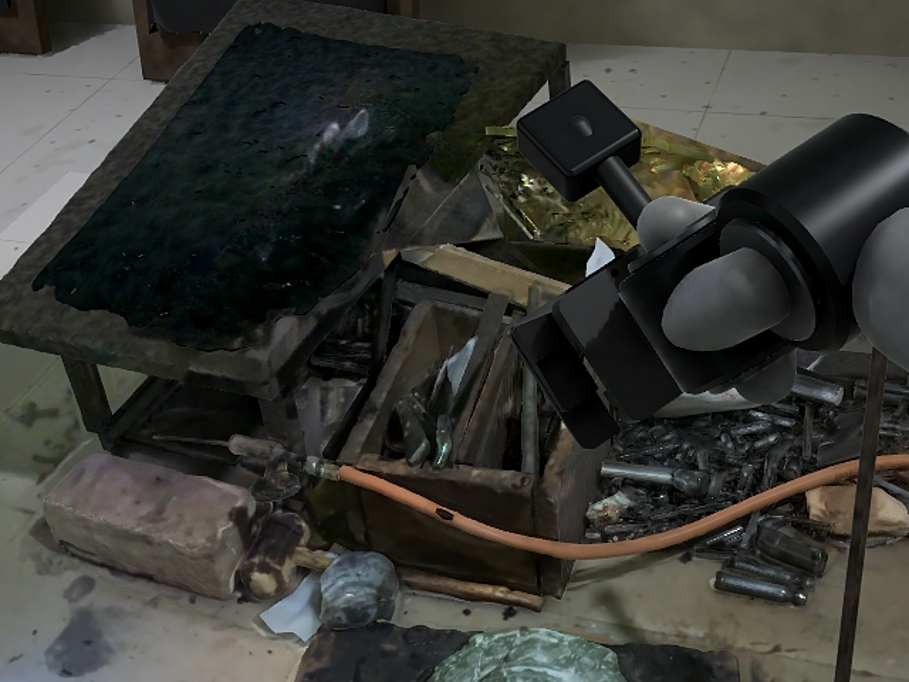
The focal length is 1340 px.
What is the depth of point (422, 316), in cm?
167.0
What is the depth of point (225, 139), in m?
1.852
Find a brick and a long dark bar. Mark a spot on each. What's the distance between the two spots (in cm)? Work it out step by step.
Brick: pixel (196, 516), depth ~ 152.4 cm
Long dark bar: pixel (869, 469), depth ~ 105.4 cm
Difference in the image plane ~ 62.6 cm
Depth difference = 152.4 - 105.4 = 47.0 cm
Distance = sqrt(difference in the image plane**2 + depth difference**2) = sqrt(62.6**2 + 47.0**2) = 78.3 cm
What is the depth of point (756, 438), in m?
1.635
